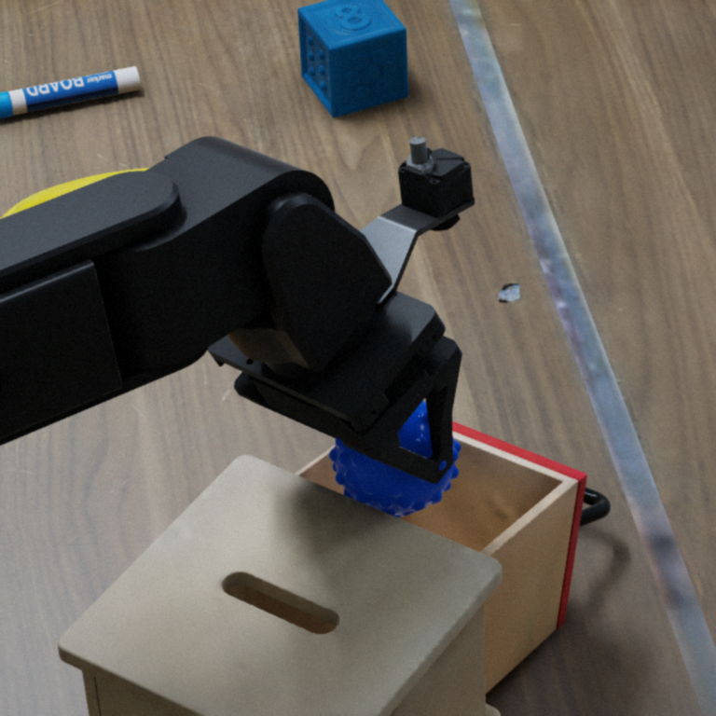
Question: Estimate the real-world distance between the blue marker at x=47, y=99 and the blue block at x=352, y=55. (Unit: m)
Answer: The actual distance between the blue marker at x=47, y=99 and the blue block at x=352, y=55 is close to 0.20m.

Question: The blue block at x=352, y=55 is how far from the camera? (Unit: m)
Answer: The depth at the blue block at x=352, y=55 is 1.72m.

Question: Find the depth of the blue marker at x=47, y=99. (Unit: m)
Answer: The blue marker at x=47, y=99 lies at roughly 1.76m from the camera.

